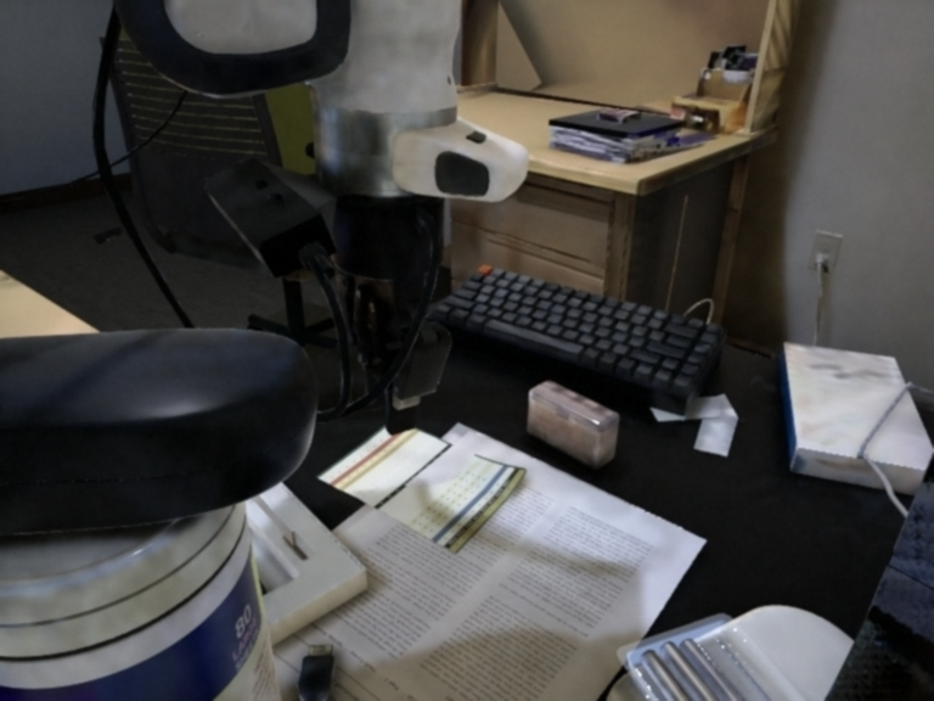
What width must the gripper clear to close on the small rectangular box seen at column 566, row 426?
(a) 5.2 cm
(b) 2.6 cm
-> a
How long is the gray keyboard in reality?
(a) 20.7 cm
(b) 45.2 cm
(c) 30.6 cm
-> c
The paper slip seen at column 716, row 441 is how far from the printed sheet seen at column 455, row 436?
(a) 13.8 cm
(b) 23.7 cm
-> b
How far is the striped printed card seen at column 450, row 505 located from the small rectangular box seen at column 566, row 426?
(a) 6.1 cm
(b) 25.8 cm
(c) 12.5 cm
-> c
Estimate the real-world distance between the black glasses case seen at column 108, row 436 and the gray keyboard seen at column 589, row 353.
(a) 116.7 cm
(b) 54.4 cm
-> b
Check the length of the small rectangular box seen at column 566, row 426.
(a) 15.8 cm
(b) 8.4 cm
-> b
